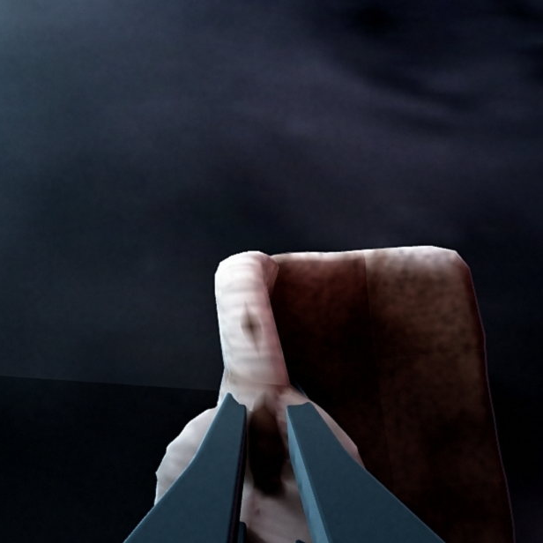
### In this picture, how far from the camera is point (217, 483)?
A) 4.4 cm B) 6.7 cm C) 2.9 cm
B) 6.7 cm

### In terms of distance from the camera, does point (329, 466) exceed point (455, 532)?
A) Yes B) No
B) No

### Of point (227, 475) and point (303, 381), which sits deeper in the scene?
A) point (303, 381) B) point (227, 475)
A) point (303, 381)

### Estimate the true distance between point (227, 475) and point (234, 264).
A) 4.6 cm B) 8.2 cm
A) 4.6 cm

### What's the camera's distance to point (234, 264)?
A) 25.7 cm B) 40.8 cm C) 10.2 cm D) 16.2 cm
C) 10.2 cm

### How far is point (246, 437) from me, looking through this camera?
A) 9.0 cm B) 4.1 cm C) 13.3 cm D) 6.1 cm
A) 9.0 cm

